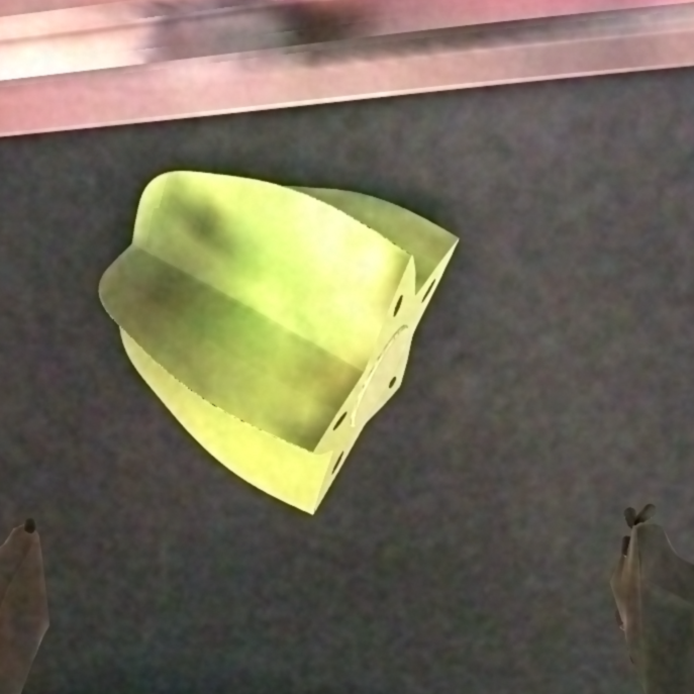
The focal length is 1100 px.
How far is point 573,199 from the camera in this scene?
0.17m

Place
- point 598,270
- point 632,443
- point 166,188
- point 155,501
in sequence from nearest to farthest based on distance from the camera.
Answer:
1. point 166,188
2. point 598,270
3. point 632,443
4. point 155,501

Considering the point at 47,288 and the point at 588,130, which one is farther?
the point at 47,288

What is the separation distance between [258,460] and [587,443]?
6.7 cm

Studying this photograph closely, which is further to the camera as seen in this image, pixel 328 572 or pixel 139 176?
pixel 328 572

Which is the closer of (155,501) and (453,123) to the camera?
(453,123)

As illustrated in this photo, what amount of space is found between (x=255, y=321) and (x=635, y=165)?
0.203 ft

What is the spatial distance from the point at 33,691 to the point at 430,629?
0.11 meters

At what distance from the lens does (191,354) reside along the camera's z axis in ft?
0.50

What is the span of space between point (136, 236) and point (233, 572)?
0.318ft

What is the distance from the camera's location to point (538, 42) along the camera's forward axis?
14.4 cm

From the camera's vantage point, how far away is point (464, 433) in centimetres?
20.4

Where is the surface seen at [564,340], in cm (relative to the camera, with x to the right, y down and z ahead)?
(3.7, -0.1, 18.9)

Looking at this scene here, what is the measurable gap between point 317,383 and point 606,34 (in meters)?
0.06

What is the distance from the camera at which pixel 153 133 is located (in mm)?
171

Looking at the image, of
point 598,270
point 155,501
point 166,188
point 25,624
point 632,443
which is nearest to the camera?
point 25,624

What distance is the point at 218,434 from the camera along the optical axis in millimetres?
170

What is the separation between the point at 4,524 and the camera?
0.23 metres

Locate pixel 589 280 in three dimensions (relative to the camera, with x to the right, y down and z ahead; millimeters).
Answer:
(39, -11, 181)

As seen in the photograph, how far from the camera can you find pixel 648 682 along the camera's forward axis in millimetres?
104

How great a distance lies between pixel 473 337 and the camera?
19.0 centimetres

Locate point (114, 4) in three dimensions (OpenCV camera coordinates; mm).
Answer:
(-33, -48, 154)

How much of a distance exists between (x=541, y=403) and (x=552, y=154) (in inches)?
1.95
